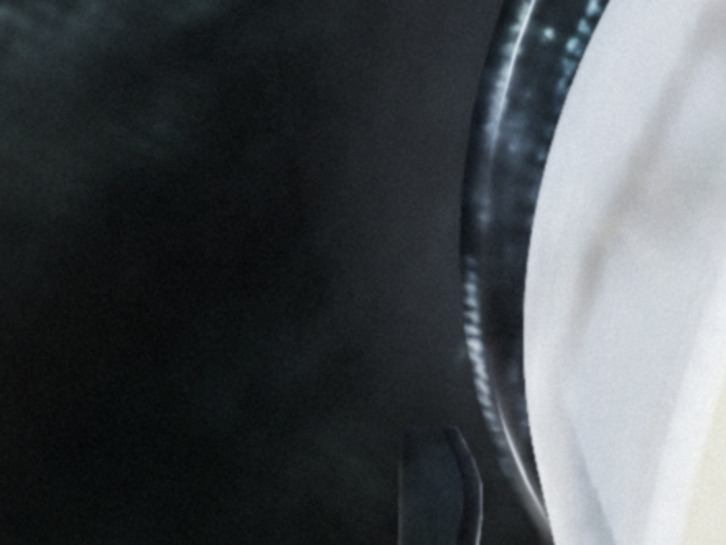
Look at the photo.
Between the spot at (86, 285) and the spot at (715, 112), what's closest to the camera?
the spot at (715, 112)
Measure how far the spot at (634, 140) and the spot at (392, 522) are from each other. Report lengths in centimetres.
11.2cm
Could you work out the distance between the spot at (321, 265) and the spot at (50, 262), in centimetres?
4.4cm
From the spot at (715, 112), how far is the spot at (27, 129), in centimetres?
12.5cm
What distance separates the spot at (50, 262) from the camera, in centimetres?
23.9cm
